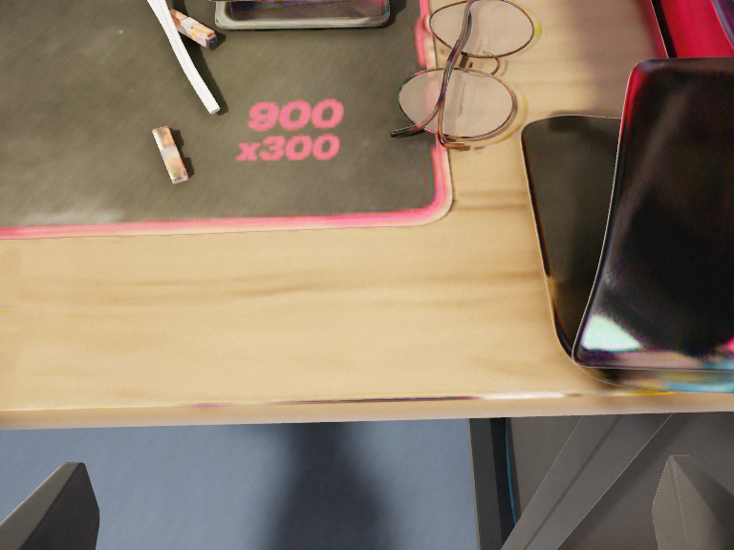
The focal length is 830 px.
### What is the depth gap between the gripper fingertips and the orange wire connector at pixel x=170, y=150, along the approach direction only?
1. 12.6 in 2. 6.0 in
1

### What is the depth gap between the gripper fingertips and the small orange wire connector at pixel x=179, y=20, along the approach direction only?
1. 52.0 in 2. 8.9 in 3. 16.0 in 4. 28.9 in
3

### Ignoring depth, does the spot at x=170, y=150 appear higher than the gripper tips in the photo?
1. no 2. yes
2

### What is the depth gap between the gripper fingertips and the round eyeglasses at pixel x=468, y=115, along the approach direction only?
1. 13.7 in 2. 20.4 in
1

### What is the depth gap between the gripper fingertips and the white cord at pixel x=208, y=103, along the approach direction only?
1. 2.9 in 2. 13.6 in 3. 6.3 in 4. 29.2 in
2

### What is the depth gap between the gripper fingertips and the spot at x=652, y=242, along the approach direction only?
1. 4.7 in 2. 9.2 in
2

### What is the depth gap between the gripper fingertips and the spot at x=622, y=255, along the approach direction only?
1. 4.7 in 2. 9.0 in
2

